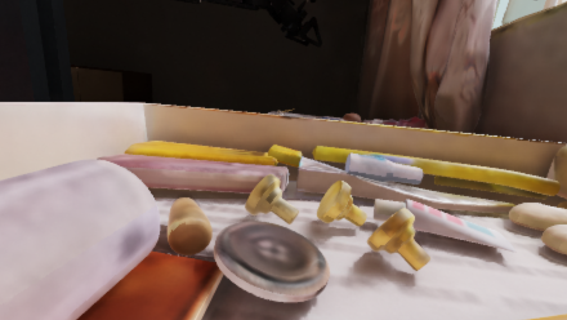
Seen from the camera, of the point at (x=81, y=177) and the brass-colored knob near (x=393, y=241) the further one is the brass-colored knob near (x=393, y=241).
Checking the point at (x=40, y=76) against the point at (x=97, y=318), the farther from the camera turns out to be the point at (x=40, y=76).
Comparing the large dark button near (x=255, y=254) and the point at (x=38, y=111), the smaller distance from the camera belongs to the large dark button near (x=255, y=254).
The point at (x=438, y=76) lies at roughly 50 centimeters from the camera.
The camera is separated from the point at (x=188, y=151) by 14 centimeters.
